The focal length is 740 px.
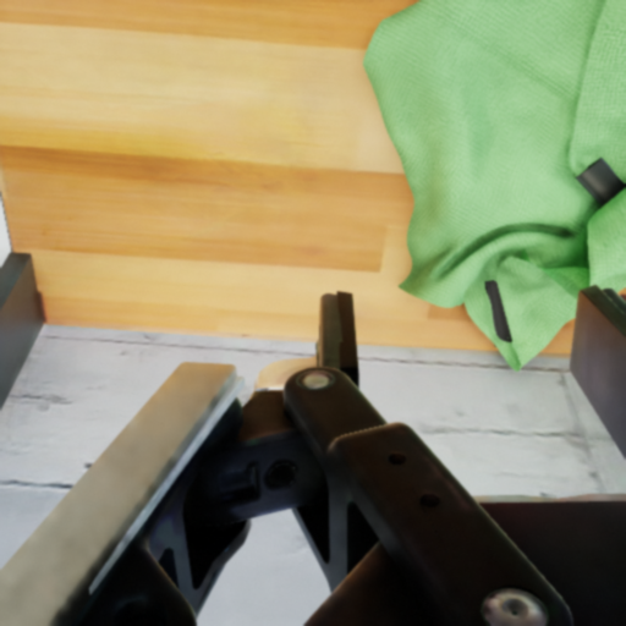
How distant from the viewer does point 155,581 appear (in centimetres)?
8.4

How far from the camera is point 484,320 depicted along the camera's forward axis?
416mm

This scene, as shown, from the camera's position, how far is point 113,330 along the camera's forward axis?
1.423ft

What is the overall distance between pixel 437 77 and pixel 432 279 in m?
0.10

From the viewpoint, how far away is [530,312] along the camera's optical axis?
0.41 meters

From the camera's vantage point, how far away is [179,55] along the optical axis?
34.2cm

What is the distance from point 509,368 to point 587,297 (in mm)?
278

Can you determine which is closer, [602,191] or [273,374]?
[273,374]

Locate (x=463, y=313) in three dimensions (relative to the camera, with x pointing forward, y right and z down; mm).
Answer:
(425, 86, 0)

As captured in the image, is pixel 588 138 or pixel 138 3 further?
pixel 588 138

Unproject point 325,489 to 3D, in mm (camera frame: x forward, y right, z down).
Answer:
(127, 2, 30)

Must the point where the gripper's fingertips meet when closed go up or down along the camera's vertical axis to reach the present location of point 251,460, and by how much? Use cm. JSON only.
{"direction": "down", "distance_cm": 2.2}

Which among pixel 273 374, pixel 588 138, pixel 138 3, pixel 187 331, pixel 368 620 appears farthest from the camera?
pixel 187 331

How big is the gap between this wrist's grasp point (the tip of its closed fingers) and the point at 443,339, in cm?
26.7

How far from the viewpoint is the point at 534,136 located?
13.99 inches

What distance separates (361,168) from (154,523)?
0.980 ft

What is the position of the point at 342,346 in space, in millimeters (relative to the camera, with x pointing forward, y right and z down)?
(140, 6, 6)

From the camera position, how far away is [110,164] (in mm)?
374

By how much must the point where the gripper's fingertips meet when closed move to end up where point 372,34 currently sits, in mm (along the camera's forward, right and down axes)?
(163, -8, -127)

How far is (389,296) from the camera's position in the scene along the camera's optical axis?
1.372ft

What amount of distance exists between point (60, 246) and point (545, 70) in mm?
262

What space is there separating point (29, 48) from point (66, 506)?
0.31 meters

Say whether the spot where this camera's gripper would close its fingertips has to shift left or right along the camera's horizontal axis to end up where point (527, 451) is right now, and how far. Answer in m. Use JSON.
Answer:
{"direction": "right", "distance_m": 0.076}

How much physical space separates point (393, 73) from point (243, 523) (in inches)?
10.32

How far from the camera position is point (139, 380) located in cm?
40.2

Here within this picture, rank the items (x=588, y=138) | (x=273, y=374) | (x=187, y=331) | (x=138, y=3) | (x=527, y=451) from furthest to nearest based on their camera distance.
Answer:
1. (x=187, y=331)
2. (x=527, y=451)
3. (x=588, y=138)
4. (x=138, y=3)
5. (x=273, y=374)

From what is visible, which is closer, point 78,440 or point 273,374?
point 273,374
